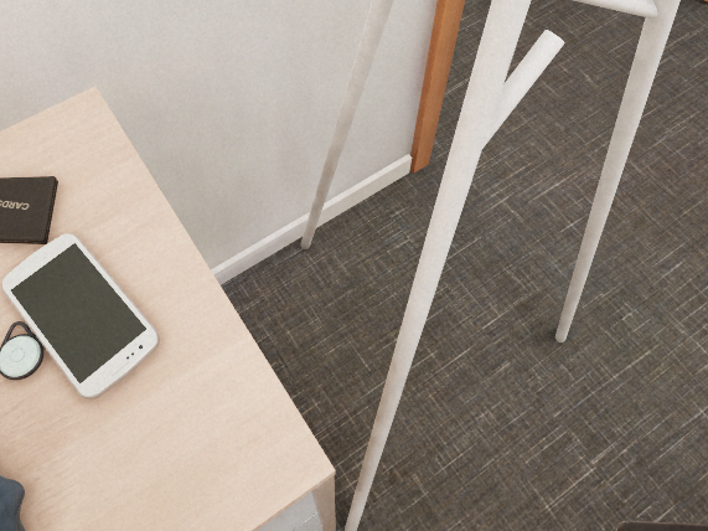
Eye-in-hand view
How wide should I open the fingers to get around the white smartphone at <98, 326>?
2.6 inches
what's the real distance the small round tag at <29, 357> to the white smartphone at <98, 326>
2.1 inches
